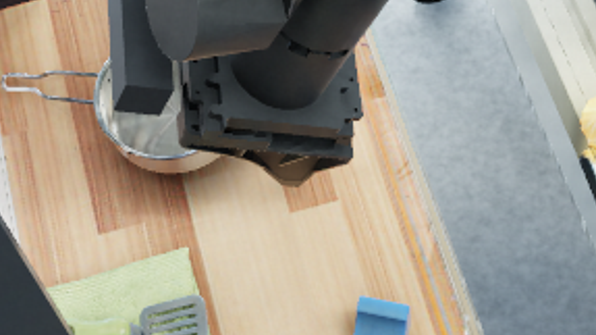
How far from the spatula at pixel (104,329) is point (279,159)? Around 145 mm
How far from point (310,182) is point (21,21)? Around 241 mm
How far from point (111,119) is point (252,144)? Around 184 mm
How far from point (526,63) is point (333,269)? Around 547 mm
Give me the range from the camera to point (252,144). Around 782 mm
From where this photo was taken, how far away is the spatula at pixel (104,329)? Around 843 mm
